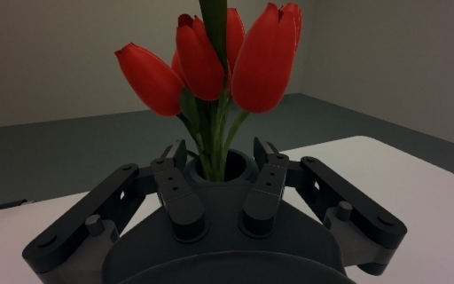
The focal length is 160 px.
Query: Report fingertip-to-point 223,120 range.
1. 0.015 m 2. 0.026 m
Result: 2.
Query: In the image from the wrist camera, what shift lines the gripper up on point 438,247?
1. 0.363 m right, 0.204 m down 2. 0.363 m right, 0.204 m up 3. 0.363 m left, 0.204 m up 4. 0.363 m left, 0.204 m down
Result: 1.
Query: What movement along the gripper's own three axes takes its tips to point 27,283?
1. 0.298 m right, 0.232 m up, 0.024 m forward 2. 0.298 m left, 0.232 m down, 0.024 m forward 3. 0.298 m left, 0.232 m up, 0.024 m forward 4. 0.298 m right, 0.232 m down, 0.024 m forward
Result: 2.
Query: Does the TCP fall short of point 438,247 after 0.01 m along its heading?
1. No 2. Yes
Result: 2.
